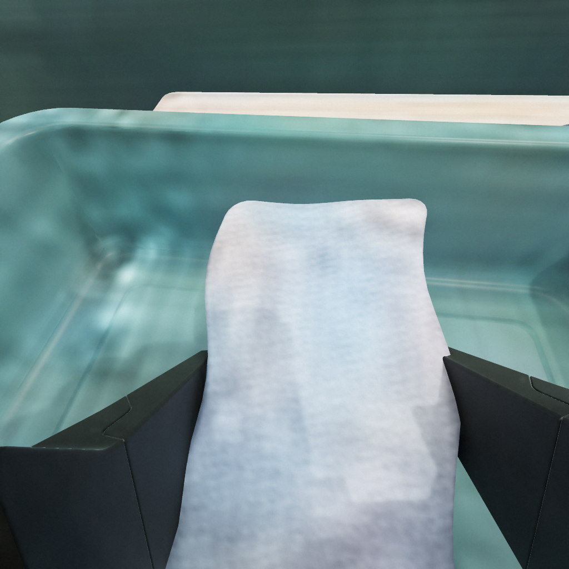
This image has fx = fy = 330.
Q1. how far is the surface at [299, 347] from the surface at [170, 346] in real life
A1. 7.6 centimetres

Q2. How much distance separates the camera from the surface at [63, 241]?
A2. 15.4 centimetres

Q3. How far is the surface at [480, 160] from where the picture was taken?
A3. 12.1 centimetres

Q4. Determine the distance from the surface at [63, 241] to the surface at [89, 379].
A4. 6.7 centimetres

